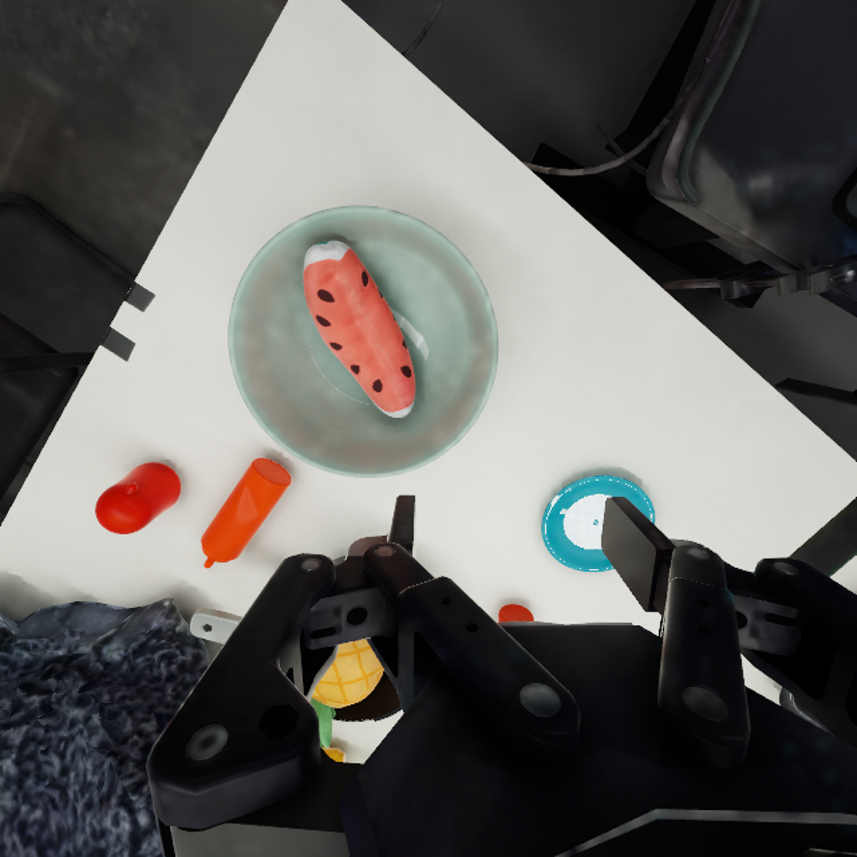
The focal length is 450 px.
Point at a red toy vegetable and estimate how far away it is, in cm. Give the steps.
Position in the image: (138, 494)
Edges: (123, 478), (153, 519)
Size in pixels = √((153 - 123)² + (519 - 478)²) = 51 px
True size ≈ 4.1 cm
Distance from the camera = focal length · true size / size in pixels = 450 · 4.1 / 51 = 36.2 cm
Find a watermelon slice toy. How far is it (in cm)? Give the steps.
Position in the image: (367, 319)
Edges: (310, 247), (409, 412)
Size in pixels = √((409 - 310)² + (412 - 247)²) = 192 px
True size ≈ 12.7 cm
Distance from the camera = focal length · true size / size in pixels = 450 · 12.7 / 192 = 29.8 cm
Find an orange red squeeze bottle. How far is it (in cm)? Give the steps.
Position in the image: (225, 528)
Edges: (206, 568), (277, 463)
Size in pixels = √((277 - 206)² + (568 - 463)²) = 127 px
True size ≈ 11.4 cm
Distance from the camera = focal length · true size / size in pixels = 450 · 11.4 / 127 = 40.4 cm
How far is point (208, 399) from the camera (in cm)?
37.5
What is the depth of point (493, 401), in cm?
38.0
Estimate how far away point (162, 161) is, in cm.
100.3
